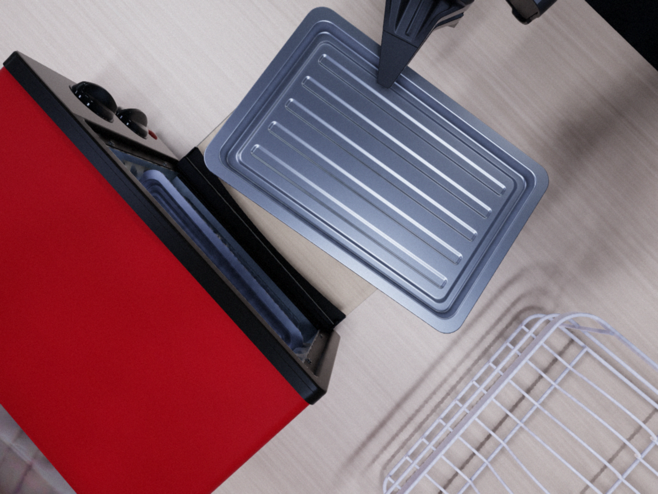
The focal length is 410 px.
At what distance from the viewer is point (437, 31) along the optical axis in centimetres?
45.7

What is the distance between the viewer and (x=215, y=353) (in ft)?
0.920

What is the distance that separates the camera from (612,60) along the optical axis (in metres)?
0.444

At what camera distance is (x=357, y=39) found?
0.310 meters

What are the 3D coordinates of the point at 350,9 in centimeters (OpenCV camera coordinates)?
(2.4, -26.7, 46.4)

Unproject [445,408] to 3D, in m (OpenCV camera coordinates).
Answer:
(0.129, 0.178, 0.459)

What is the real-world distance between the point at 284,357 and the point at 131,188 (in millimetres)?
155

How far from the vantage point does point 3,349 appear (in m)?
0.294

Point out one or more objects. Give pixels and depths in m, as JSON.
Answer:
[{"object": "baking tray", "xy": [366, 162], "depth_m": 0.313}, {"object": "white wire rack", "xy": [612, 332], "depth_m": 0.349}]

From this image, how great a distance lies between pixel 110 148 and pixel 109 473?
239mm

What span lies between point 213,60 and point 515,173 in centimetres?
35.4

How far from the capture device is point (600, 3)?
702mm

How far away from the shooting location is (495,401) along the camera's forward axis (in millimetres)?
428

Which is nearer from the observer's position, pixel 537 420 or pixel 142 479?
pixel 142 479

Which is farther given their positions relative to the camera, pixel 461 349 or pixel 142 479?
pixel 461 349

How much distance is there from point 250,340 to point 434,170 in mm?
185

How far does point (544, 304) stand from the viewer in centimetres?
45.0

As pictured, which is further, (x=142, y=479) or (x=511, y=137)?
(x=511, y=137)
